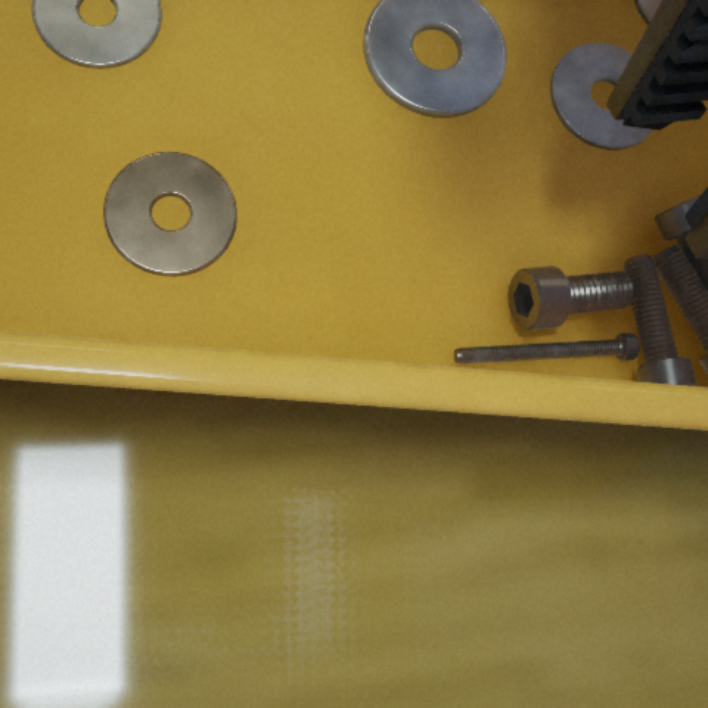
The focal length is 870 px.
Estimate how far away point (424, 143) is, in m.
0.17
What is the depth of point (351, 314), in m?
0.16
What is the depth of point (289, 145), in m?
0.17
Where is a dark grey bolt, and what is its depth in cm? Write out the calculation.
Pixel: (552, 298)
Edges: (508, 301), (635, 287)
Size in the image = sqrt((635 - 508)^2 + (301 - 287)^2) = 128 px
Physical size: about 2.4 cm
Distance from the camera = focal length * physical size / size in the image = 870 * 2.4 / 128 = 16.3 cm
